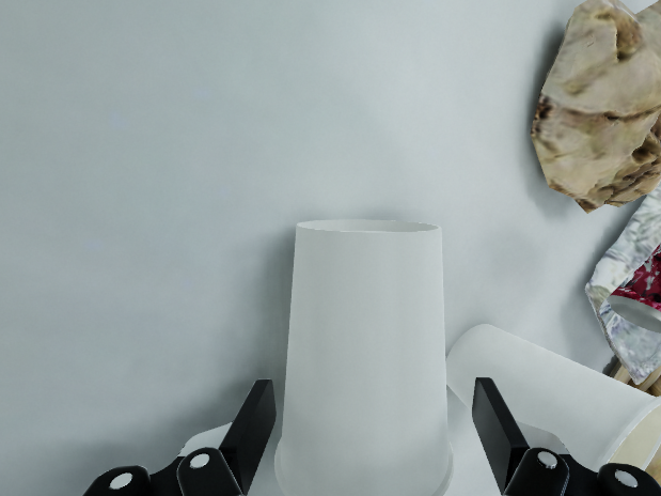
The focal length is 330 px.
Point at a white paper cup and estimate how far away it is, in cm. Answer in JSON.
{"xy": [363, 370], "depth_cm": 10.8}
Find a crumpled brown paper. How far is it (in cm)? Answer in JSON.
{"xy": [580, 137], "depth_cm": 17.2}
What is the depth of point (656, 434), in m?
0.18
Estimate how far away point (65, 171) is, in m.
0.10
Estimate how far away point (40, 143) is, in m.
0.10
